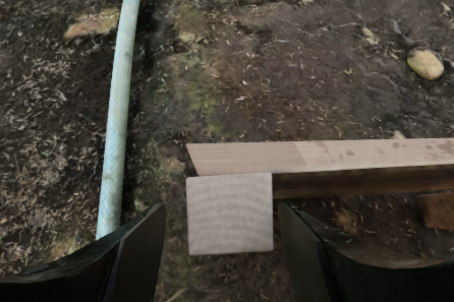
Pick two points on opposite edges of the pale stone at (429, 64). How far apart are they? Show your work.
True span ≈ 5.6 cm
Edge pixels: (409, 51), (441, 73)
Span in pixels = √((441 - 409)² + (73 - 51)²) = 39 px
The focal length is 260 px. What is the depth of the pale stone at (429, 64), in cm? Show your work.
Distance from the camera = focal length × true span / span in pixels = 260 × 5.6 / 39 = 37.3 cm
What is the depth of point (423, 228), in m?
0.31
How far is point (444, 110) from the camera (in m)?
0.38
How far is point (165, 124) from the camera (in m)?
0.33
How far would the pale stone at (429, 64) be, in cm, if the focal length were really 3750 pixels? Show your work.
Distance from the camera = focal length × true span / span in pixels = 3750 × 5.6 / 39 = 538.5 cm
